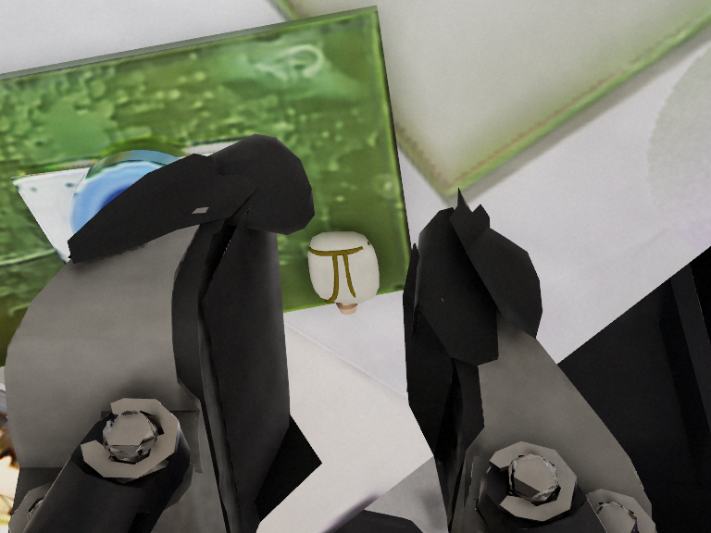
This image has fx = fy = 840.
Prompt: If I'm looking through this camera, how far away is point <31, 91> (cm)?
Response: 15 centimeters

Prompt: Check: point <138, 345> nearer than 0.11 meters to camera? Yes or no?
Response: yes

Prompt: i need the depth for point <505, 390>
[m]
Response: 0.10 meters

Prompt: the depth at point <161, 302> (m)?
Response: 0.08 meters

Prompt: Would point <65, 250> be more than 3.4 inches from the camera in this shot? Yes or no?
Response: yes

